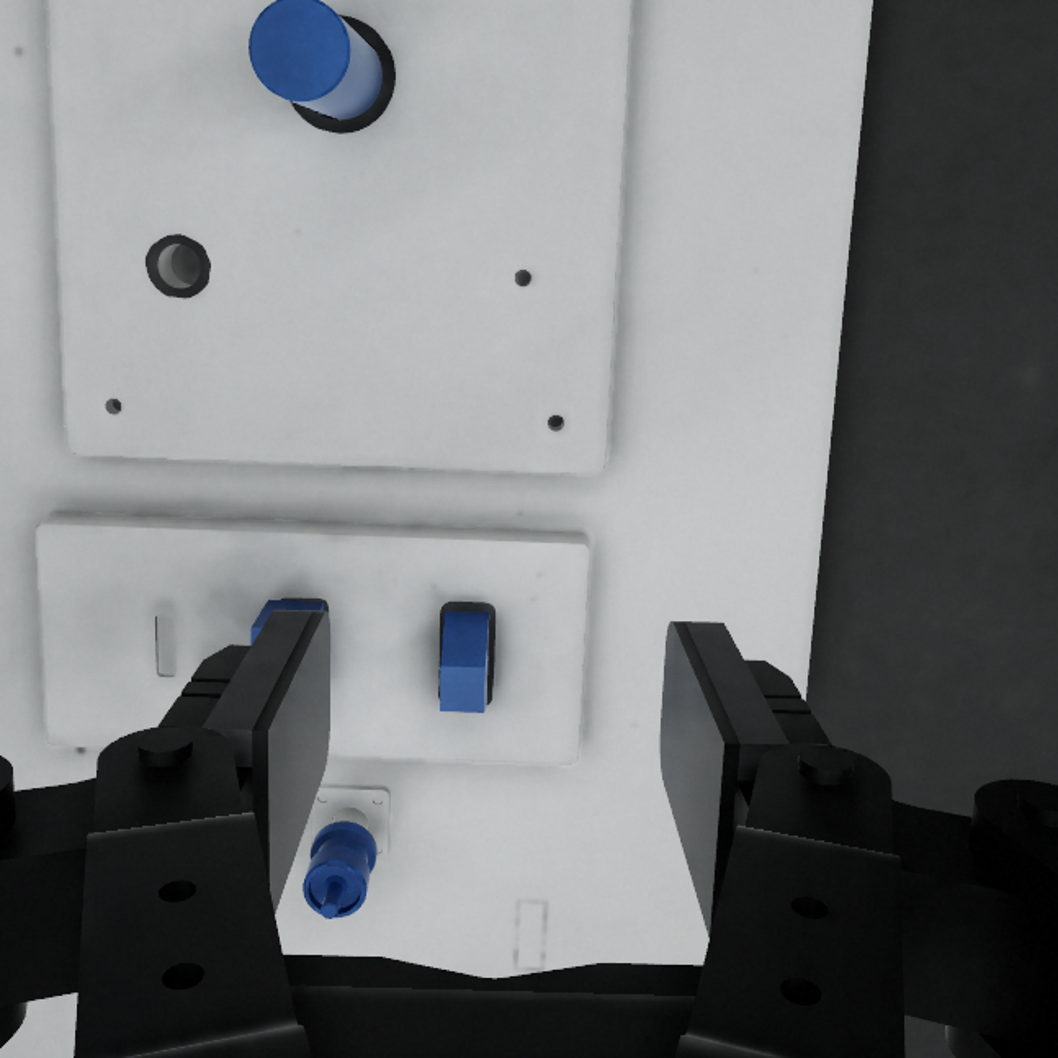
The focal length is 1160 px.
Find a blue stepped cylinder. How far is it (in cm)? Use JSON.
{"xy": [331, 882], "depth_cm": 24.0}
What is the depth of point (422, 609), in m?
0.246
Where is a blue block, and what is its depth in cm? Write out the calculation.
Position in the image: (460, 690)
Edges: (462, 712), (465, 611)
Span in the image = sqrt((465 - 462)^2 + (712 - 611)^2) = 101 px
Real span ≈ 2.1 cm
Distance from the camera = focal length * real span / span in the image = 1160 * 2.1 / 101 = 24.1 cm
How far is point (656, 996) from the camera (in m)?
0.079
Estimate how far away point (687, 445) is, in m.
0.247
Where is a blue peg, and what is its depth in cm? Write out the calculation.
Position in the image: (332, 77)
Edges: (279, 96), (348, 26)
Span in the image = sqrt((348 - 279)^2 + (96 - 26)^2) = 98 px
Real span ≈ 1.6 cm
Distance from the camera = focal length * real span / span in the image = 1160 * 1.6 / 98 = 18.9 cm
